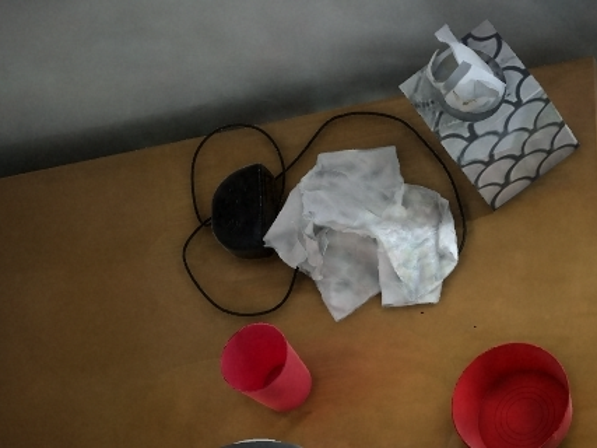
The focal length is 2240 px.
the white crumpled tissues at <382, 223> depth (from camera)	2.32 m
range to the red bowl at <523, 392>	2.22 m
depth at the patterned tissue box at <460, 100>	2.18 m
